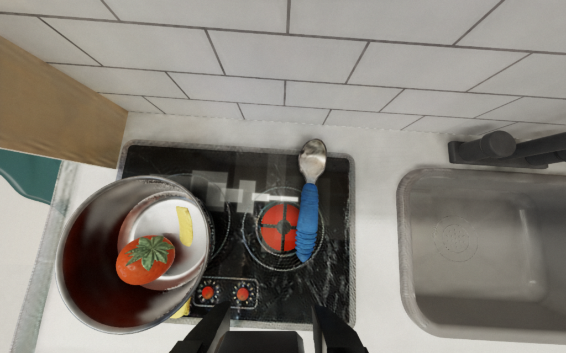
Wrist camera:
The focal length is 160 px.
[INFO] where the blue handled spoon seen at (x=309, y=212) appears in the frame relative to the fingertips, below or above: above
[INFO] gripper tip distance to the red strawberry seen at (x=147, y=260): 11.1 cm
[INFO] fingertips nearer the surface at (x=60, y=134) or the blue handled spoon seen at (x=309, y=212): the blue handled spoon seen at (x=309, y=212)
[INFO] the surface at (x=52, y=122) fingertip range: 23.5 cm
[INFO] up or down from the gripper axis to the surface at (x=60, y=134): up
